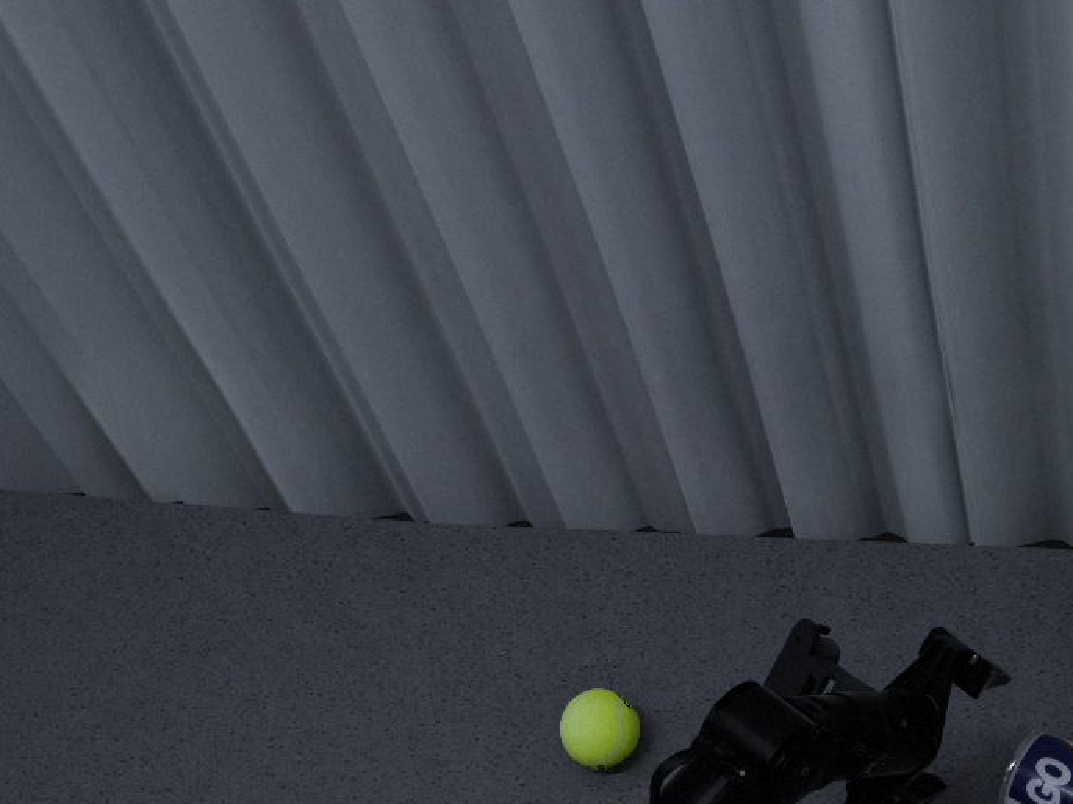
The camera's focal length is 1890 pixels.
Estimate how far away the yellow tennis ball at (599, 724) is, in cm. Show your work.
Actual size ≈ 6.6 cm
Edge pixels: (599, 688), (599, 767)
Size in pixels = 767 - 688 = 79 px
Distance from the camera = focal length · actual size / size in pixels = 1890 · 6.6 / 79 = 157.9 cm
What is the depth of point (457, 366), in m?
1.65
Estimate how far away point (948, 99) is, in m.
1.28
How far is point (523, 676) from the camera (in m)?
1.69
